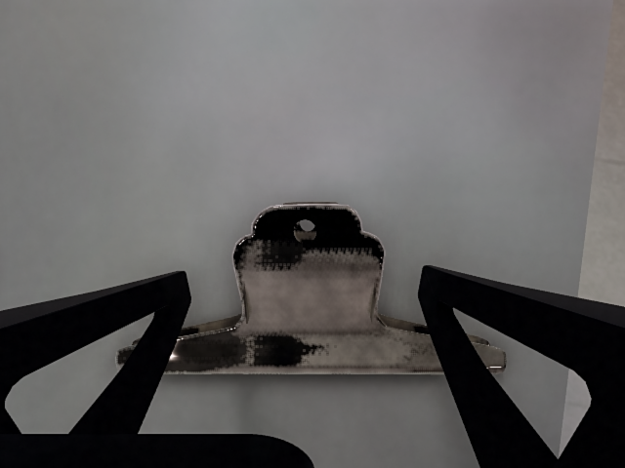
What distance is the silver metal clip at pixel x=316, y=303 from the camera at?
112 mm
Could you estimate how far the surface at x=386, y=338 is from the camera?
120 mm
Check which of the surface at x=347, y=317 and the surface at x=138, y=355 is farther from the camera.
the surface at x=347, y=317
What's the distance to the surface at x=270, y=250 from the camera position?
100 mm
